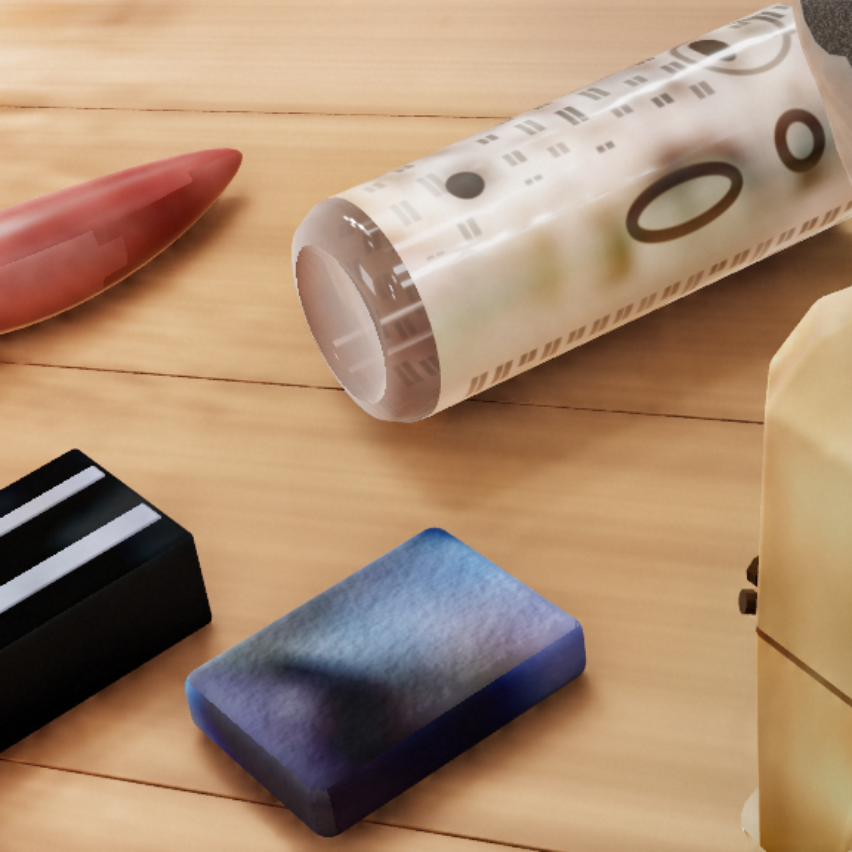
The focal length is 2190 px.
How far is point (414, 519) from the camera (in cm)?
57.1
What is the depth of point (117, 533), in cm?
54.3
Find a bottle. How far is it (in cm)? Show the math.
Location: (453, 312)
Opposite edges: (526, 112), (619, 325)
Span in pixels = sqrt((619 - 526)^2 + (325 - 112)^2) = 232 px
Actual span ≈ 6.3 cm
Distance = focal length * actual span / span in pixels = 2190 * 6.3 / 232 = 59.5 cm
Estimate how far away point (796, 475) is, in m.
0.269
